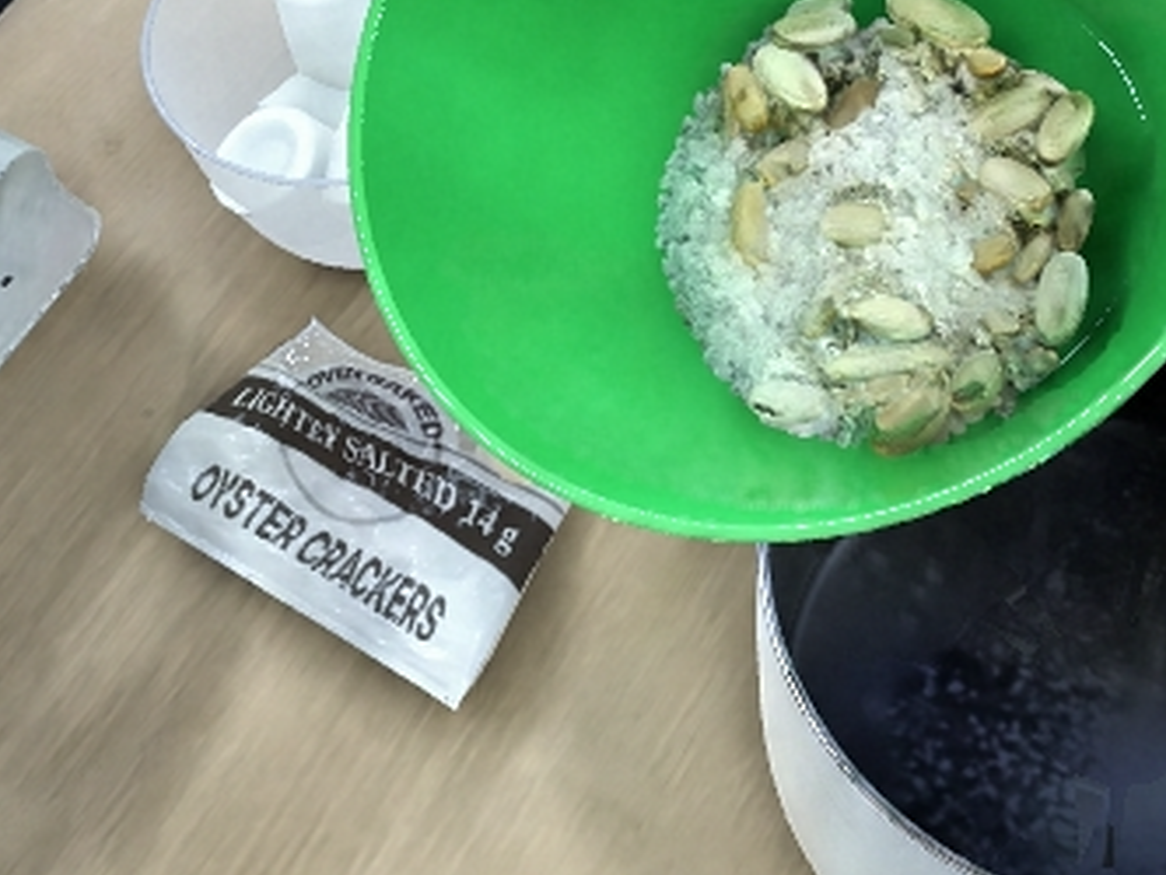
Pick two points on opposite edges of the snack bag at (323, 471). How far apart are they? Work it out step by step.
Actual size ≈ 9.0 cm
Endpoints: (213, 402), (521, 595)
Size in pixels = √((521 - 213)² + (595 - 402)²) = 363 px
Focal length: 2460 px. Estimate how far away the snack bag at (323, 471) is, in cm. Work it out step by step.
Depth = focal length · actual size / size in pixels = 2460 · 9.0 / 363 = 61.0 cm
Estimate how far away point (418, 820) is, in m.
0.549
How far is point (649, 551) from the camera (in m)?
0.586
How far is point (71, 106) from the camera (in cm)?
65.7
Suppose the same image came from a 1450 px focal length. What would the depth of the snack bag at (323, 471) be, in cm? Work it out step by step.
Depth = focal length · actual size / size in pixels = 1450 · 9.0 / 363 = 36.0 cm
